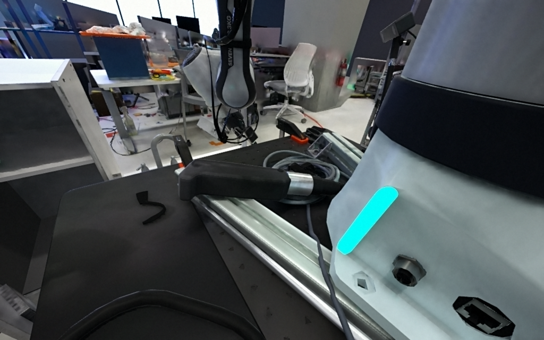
Of the translucent bottle at 130,127 and the coiled gray cable at 298,201, which one is farther from the camera? Answer: translucent bottle
Let me know whether the orange tray at 121,35 is farther from the camera than 0.54 meters. Answer: yes
Tell me the distance between the camera and pixel 295,144. [m] Round it. Answer: 0.46
Compare pixel 396,122 with the blue box at 121,58: which one is closer to the camera? Answer: pixel 396,122
How far into the scene is pixel 29,143, counting from the camera, in m? Round it. Answer: 0.46
I'm checking: the light gray office chair at 292,70 further than 4.1 meters from the camera? Answer: no
